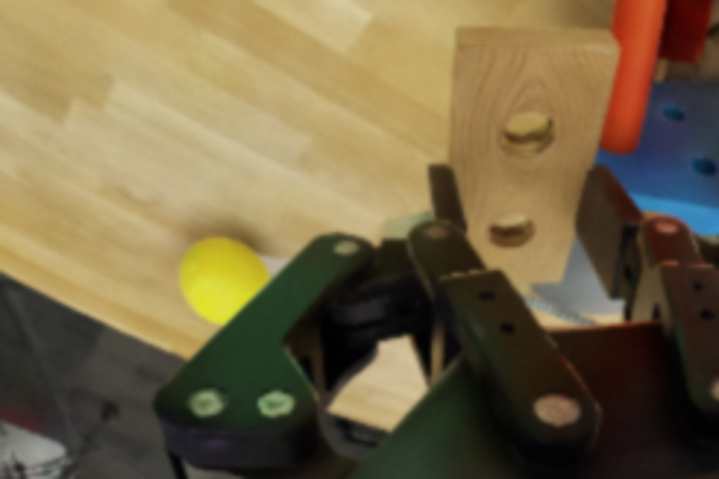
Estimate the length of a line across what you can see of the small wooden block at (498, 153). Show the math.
Real size ≈ 4.1 cm
Endpoints: (446, 150), (595, 159)
Apparent size = √((595 − 446)² + (159 − 150)²) = 149 px
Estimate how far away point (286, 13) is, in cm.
29.1
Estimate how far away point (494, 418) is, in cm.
8.0
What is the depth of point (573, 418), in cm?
7.2
